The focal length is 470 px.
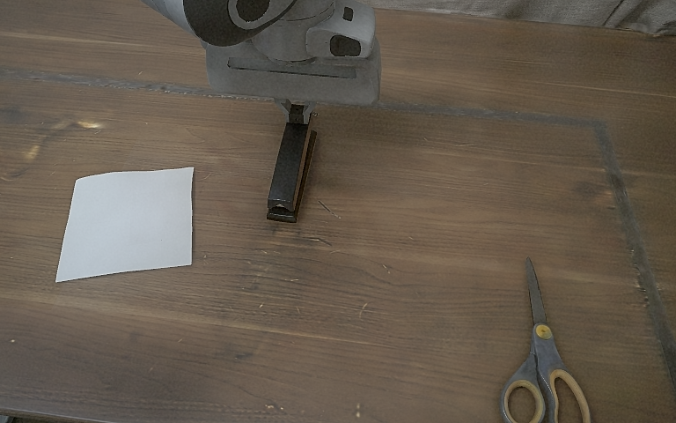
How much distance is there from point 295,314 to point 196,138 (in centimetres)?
30.0

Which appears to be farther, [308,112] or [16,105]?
[16,105]

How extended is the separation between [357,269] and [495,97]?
372 millimetres

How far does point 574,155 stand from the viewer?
651 mm

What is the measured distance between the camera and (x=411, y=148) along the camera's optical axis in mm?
653

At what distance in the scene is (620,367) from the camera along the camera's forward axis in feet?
1.57

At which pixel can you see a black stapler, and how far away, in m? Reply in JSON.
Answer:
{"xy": [284, 181], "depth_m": 0.556}

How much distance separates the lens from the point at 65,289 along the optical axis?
0.52m

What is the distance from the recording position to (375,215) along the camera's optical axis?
584 millimetres

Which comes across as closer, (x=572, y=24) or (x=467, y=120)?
(x=467, y=120)

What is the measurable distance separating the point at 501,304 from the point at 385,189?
0.652ft

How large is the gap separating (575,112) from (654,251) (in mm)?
243

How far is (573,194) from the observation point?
61.1cm

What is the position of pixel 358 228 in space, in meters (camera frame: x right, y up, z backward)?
(0.025, -0.021, -0.572)

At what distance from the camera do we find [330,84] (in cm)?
52.7

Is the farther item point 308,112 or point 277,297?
point 308,112

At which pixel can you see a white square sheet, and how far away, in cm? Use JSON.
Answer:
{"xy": [112, 221], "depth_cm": 56.8}

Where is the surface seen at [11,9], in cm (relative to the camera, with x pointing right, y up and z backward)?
(-57.7, 35.7, -82.9)

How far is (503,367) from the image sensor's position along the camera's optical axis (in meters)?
0.48

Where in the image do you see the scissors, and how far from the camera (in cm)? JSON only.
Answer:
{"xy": [539, 363], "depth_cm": 46.8}
